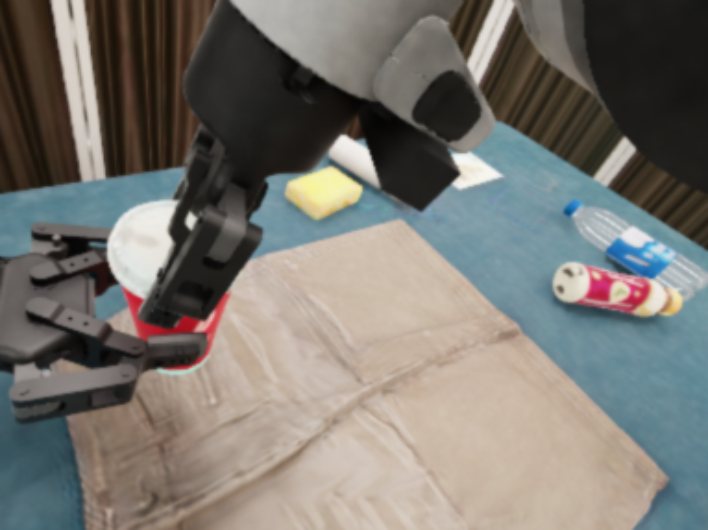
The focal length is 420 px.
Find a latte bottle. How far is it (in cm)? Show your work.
Position in the image: (625, 287)
Edge pixels: (554, 278), (670, 303)
Apparent size = √((670 − 554)² + (303 − 278)²) = 119 px
Actual size ≈ 16.2 cm
Depth = focal length × actual size / apparent size = 420 × 16.2 / 119 = 57.2 cm
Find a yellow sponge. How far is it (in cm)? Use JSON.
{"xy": [317, 187], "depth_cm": 62.4}
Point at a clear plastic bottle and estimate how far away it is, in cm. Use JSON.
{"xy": [640, 250], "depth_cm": 67.0}
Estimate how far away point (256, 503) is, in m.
0.33
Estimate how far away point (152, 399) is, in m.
0.37
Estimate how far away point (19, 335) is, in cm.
23.4
